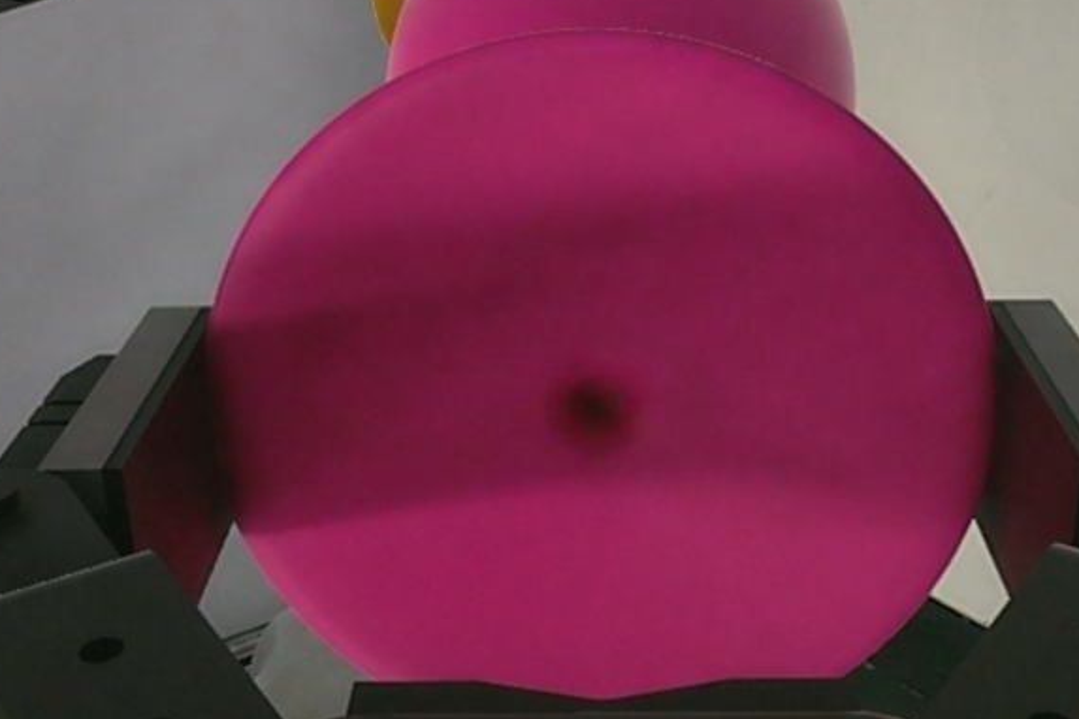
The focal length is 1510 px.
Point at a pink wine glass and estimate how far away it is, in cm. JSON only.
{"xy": [475, 398], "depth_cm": 14.7}
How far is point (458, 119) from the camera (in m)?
0.132
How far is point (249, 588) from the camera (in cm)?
127.9
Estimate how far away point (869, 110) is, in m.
0.798
